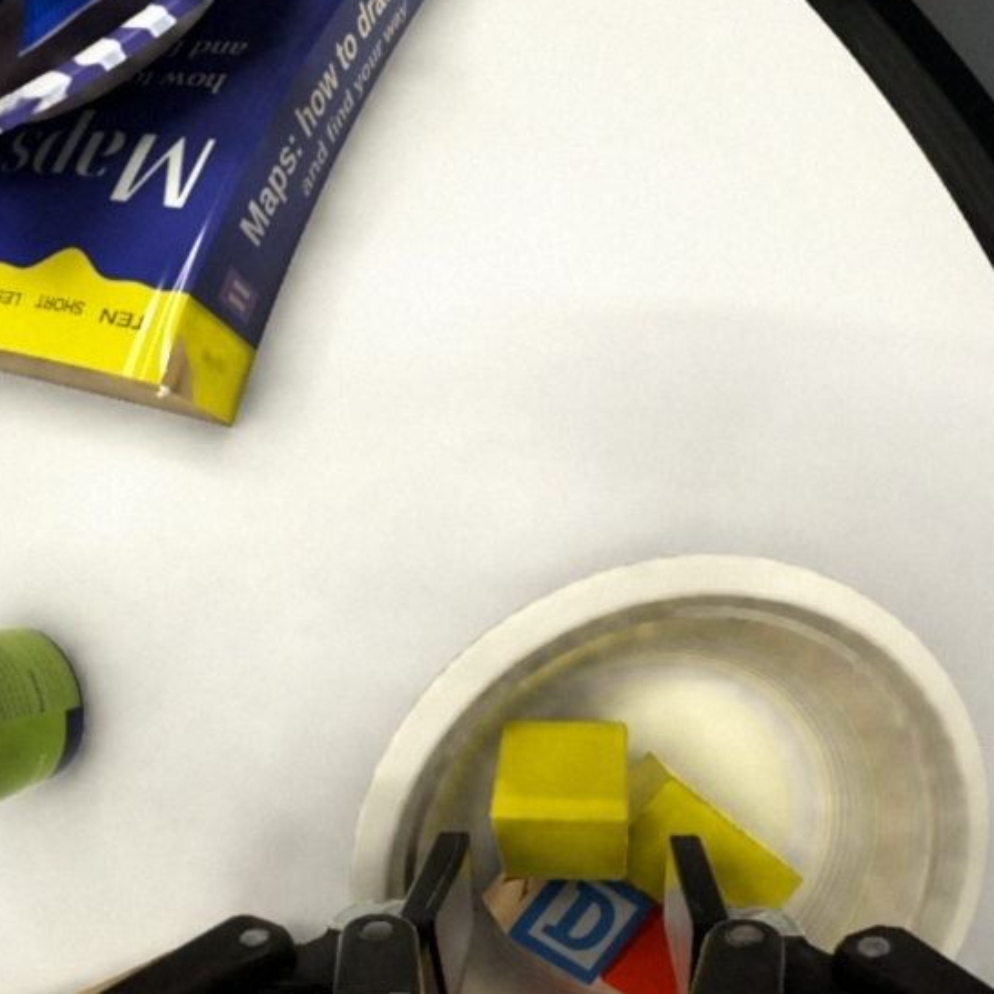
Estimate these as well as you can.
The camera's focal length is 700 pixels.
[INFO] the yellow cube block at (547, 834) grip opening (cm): 2.8
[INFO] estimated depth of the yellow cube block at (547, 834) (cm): 14.3
